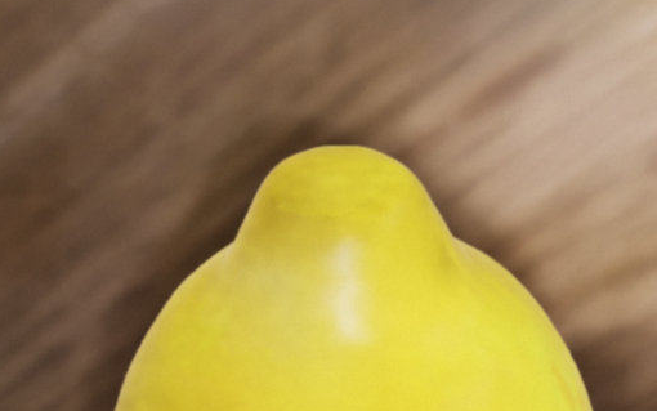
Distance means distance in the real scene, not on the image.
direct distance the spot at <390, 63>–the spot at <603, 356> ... 5.1 centimeters
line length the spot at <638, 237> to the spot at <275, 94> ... 5.1 centimeters
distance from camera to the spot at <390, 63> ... 17.4 centimeters
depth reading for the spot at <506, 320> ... 14.9 centimeters
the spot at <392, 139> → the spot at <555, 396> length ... 4.4 centimeters
